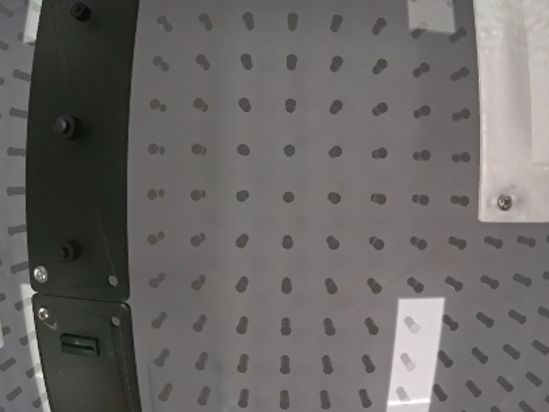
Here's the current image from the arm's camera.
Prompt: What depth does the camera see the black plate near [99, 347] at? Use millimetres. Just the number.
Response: 223

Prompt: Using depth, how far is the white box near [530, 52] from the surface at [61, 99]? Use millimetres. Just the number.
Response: 281

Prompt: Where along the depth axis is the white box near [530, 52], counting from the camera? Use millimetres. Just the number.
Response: 199

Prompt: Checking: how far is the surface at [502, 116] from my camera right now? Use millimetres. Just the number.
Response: 206

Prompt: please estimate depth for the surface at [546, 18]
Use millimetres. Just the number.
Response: 177

